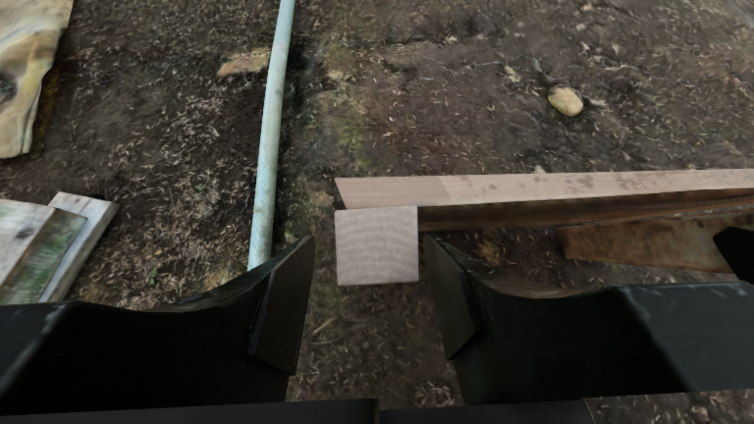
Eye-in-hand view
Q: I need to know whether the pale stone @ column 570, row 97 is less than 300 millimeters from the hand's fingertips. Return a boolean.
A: False
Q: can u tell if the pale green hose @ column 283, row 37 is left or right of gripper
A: Left!
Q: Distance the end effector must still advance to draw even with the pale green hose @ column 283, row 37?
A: 39.8 centimeters or so.
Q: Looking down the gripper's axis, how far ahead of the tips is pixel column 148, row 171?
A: 21.3 centimeters forward.
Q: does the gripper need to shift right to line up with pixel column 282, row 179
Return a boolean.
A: False
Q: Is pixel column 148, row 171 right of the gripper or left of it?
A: Left, I think.
